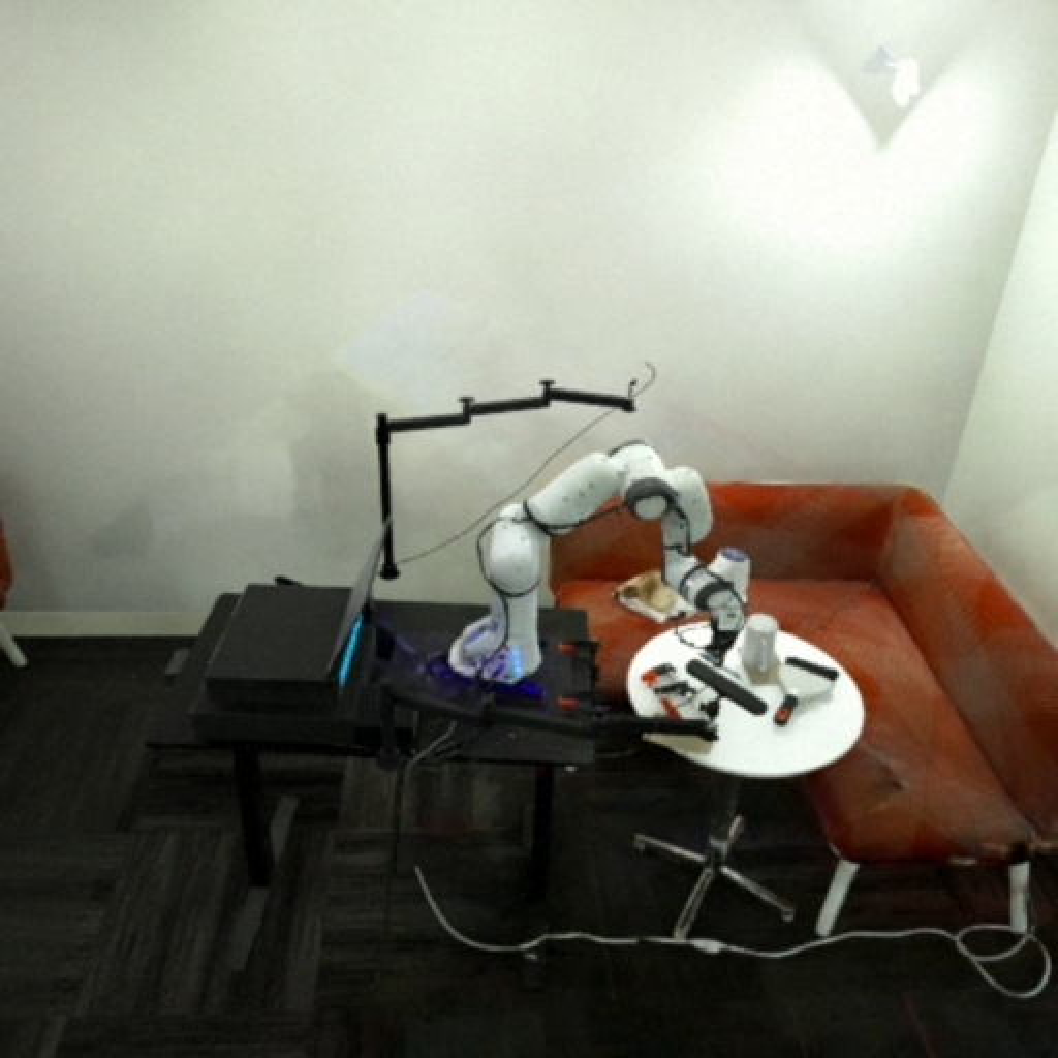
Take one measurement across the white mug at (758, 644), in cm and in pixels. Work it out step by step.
Actual size ~ 14.3 cm
Endpoints: (754, 668), (764, 615)
Size in the image = sqrt((764 - 754)**2 + (668 - 615)**2) = 54 px
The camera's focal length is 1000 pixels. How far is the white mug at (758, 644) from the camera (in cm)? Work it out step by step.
Depth = focal length * actual size / size in the image = 1000 * 14.3 / 54 = 264.8 cm
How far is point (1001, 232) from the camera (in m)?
3.29
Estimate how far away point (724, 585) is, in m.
2.42
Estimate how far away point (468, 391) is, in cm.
345.8
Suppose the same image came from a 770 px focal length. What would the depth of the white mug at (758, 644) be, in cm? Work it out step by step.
Depth = focal length * actual size / size in the image = 770 * 14.3 / 54 = 203.9 cm
